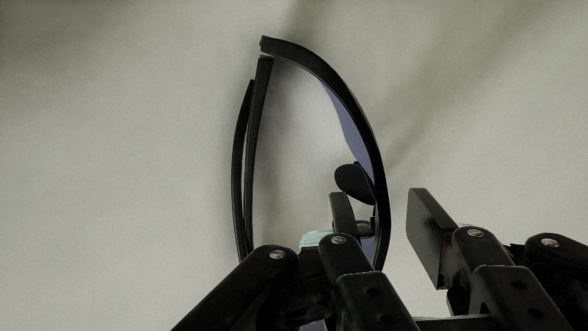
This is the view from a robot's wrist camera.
**How much space is there between your fingertips and the black sunglasses seen at (x=358, y=137), in cm? Answer in JSON.**
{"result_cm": 3.1}

**wrist cam says up or down from the gripper's centerline for pixel (x=416, y=126)? Answer in JSON.**
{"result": "up"}

**Current distance from fingertips to pixel (x=397, y=148), in cm? Answer in JSON.**
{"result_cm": 4.4}

**Robot, how far forward along the approach axis is pixel (x=374, y=81) from your fingertips, in cm? Answer in JSON.**
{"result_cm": 3.1}

**The gripper needs to line up with pixel (x=416, y=126); what side-to-side move does that take, in cm? Answer in JSON. Positive means right.**
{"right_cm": 2.6}

**Give the along-axis distance from the fingertip plane to pixel (x=416, y=126). [cm] Answer in JSON.**
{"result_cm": 4.2}

